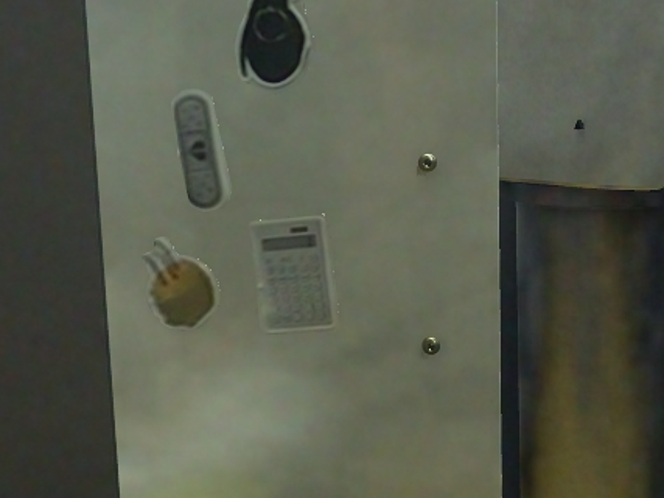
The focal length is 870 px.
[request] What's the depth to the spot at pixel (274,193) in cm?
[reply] From where the picture was taken, the spot at pixel (274,193) is about 45.0 cm away.
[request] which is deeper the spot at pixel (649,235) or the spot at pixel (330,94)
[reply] Ranking the spot at pixel (649,235) and the spot at pixel (330,94) by depth, the farther comes out as the spot at pixel (649,235).
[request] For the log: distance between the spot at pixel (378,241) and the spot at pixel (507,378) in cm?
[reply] As the crow flies, the spot at pixel (378,241) to the spot at pixel (507,378) is 175.8 cm.
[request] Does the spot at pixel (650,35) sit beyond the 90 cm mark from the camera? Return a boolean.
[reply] false
